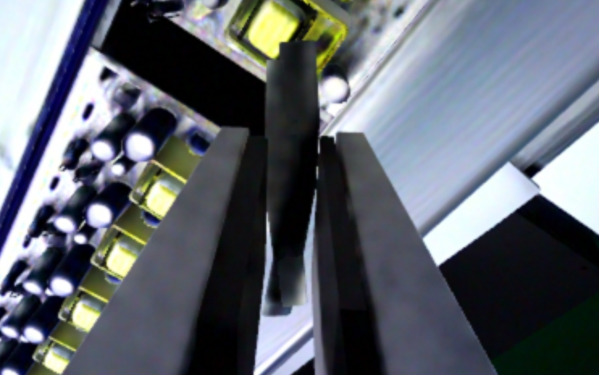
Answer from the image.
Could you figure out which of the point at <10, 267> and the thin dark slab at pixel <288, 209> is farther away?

the point at <10, 267>

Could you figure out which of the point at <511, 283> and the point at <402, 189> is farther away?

the point at <511, 283>

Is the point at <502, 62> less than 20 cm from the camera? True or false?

true

